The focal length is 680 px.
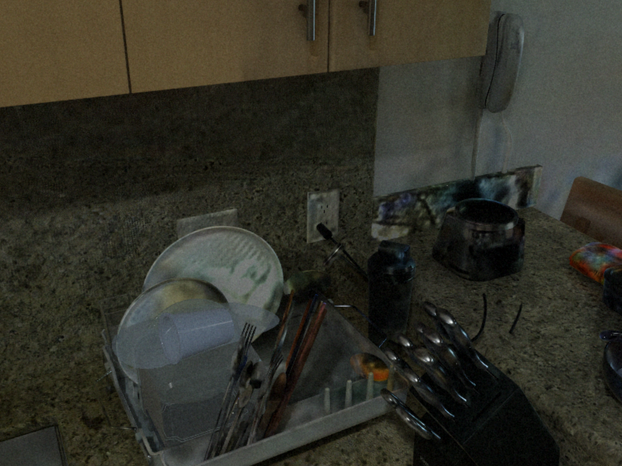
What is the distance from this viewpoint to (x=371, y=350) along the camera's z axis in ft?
3.973

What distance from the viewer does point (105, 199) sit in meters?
1.187

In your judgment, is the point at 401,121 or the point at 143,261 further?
the point at 401,121

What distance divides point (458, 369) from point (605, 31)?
105.8 cm

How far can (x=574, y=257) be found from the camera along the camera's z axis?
1393mm

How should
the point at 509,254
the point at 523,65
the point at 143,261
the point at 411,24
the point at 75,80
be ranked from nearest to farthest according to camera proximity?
the point at 75,80, the point at 411,24, the point at 143,261, the point at 509,254, the point at 523,65

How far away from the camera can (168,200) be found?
4.071ft

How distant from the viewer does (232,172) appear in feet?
4.186

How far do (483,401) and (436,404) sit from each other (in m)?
0.068

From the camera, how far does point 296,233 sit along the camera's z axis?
1401mm

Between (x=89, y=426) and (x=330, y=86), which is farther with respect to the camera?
(x=330, y=86)

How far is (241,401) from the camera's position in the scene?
977 millimetres

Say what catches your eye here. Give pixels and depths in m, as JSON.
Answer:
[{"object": "knife", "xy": [426, 392], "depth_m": 0.889}, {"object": "frosted beaker", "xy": [202, 332], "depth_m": 0.996}]

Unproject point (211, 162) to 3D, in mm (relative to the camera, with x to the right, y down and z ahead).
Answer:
(-182, -130, 1248)

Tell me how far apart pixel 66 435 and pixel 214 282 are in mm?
346

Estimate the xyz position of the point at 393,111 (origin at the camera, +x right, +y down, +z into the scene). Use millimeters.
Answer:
(171, -251, 1407)

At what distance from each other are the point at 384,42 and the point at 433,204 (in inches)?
24.80

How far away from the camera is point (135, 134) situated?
3.818ft
